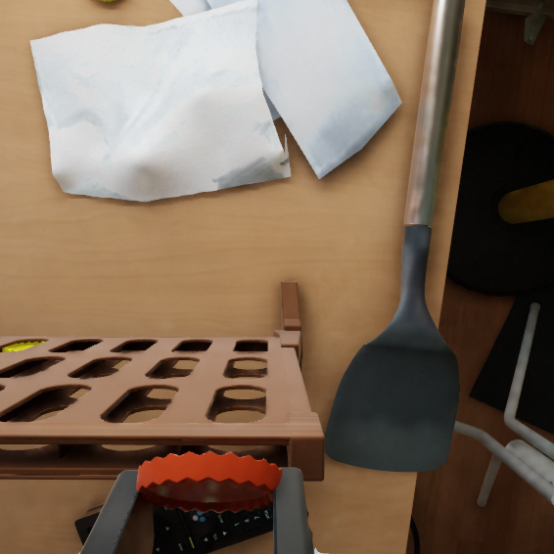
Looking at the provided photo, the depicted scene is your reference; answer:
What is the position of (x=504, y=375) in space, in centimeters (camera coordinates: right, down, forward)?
(48.2, 20.9, 114.4)

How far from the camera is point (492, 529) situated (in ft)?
3.788

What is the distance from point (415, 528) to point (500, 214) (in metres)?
0.678

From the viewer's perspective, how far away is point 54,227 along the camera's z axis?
393mm

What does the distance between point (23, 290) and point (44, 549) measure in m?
0.197

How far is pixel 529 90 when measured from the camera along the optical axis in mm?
1136

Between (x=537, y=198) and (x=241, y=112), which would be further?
(x=537, y=198)

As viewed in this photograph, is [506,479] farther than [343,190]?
Yes

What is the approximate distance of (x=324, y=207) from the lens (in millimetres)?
395

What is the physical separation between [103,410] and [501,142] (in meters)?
1.090

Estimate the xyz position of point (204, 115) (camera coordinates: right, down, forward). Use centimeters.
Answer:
(-5.0, -11.0, 37.3)

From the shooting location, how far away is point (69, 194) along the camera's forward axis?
0.393 meters

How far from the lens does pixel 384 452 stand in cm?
39.3

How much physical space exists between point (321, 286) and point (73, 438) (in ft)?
0.870

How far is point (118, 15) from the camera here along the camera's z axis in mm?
391

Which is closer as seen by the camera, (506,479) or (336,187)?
(336,187)

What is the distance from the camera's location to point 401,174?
395mm
